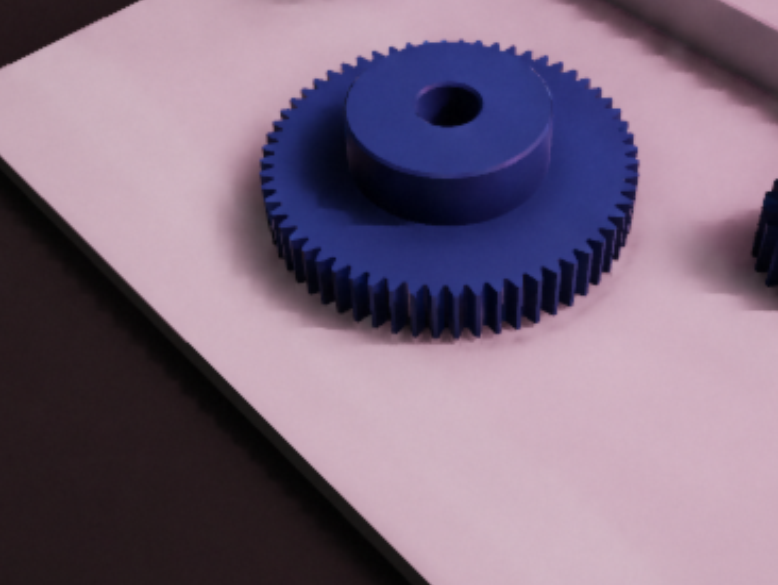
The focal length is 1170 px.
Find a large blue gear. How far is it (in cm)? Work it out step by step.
Pixel: (421, 177)
Opposite edges: (266, 207), (637, 170)
Span in the image = sqrt((637 - 266)^2 + (207 - 170)^2) = 373 px
Real span ≈ 6.0 cm
Depth = focal length * real span / span in the image = 1170 * 6.0 / 373 = 18.8 cm
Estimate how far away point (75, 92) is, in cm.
22.2
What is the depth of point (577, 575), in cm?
15.3
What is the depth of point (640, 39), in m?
0.227
